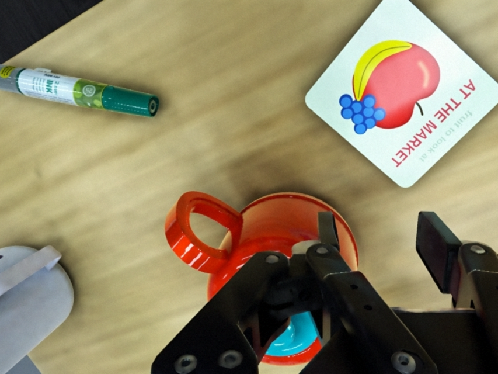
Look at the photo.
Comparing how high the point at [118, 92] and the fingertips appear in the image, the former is higher.
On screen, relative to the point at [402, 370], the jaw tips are higher.
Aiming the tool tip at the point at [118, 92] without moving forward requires 17 centimeters to the left and 6 centimeters up.
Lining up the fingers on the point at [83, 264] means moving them 24 centimeters to the left and 10 centimeters down.
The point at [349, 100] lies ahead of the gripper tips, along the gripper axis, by 8 centimeters.
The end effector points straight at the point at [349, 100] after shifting 1 centimeter to the left and 5 centimeters up.
